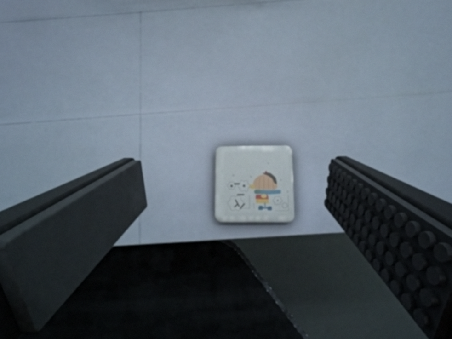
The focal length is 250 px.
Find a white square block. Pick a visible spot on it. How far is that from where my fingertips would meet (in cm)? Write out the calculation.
Where the fingertips would meet: at (234, 174), depth: about 11.4 cm
White square block: at (244, 176), depth: about 18.4 cm
Ahead = object depth - fingertip depth = 18.4 - 11.4 = 7.0 cm
Right of the fingertips: about 0.8 cm
Down from the fingertips: about -0.5 cm
Total distance = sqrt(ahead^2 + right^2 + down^2) = sqrt(7.0^2 + 0.8^2 + (-0.5)^2) = 7.1 cm
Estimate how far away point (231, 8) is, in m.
0.210
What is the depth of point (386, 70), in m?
0.198
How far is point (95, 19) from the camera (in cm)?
21.3
